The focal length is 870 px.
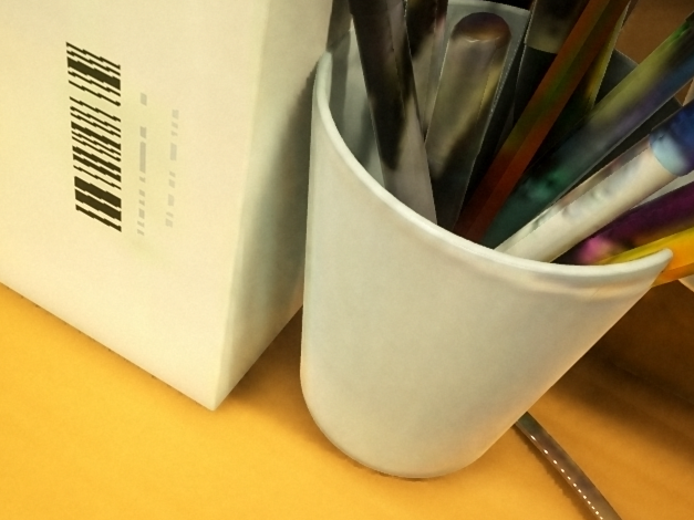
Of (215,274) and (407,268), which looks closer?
(407,268)

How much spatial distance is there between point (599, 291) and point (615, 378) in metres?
0.114

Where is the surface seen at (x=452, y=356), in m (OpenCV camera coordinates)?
(0.019, 0.018, 0.160)

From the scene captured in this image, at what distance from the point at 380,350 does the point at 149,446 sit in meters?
0.069

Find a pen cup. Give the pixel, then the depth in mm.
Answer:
(401, 305), 154 mm

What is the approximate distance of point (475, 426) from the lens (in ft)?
0.606

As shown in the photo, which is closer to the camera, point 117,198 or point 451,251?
point 451,251

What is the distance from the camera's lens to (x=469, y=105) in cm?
15.7

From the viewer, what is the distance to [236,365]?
8.30 inches

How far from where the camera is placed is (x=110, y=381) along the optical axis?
21.4 cm

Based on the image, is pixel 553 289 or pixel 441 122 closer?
pixel 553 289

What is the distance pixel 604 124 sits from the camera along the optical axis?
172 millimetres

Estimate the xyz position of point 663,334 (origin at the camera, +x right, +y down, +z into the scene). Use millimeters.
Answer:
(85, 20, 233)

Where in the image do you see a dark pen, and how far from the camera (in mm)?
[399,117], 163 mm

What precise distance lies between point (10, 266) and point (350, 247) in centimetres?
10.7

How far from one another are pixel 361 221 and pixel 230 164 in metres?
0.028

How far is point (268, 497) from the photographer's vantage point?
201 millimetres

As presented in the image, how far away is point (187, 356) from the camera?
203mm

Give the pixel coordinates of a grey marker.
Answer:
(459, 81)

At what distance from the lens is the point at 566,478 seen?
215 millimetres
